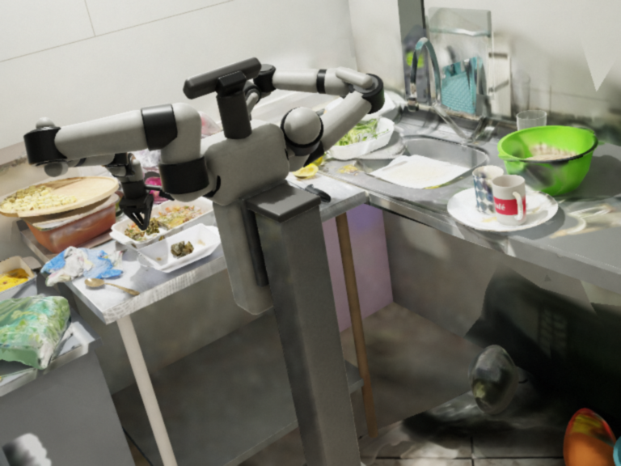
the white rectangular dish seen at (168, 262) z distance from camera: 6 ft
nearest to cam (the green basin seen at (566, 156)|the mug seen at (507, 195)): the mug
the point at (200, 205) depth (from camera): 7 ft
the white plate seen at (466, 204) distance to camera: 6 ft
depth reading for the point at (198, 75): 5 ft
the point at (485, 142) depth estimate: 8 ft
the point at (198, 75) to the green basin seen at (566, 156) straight line: 4 ft
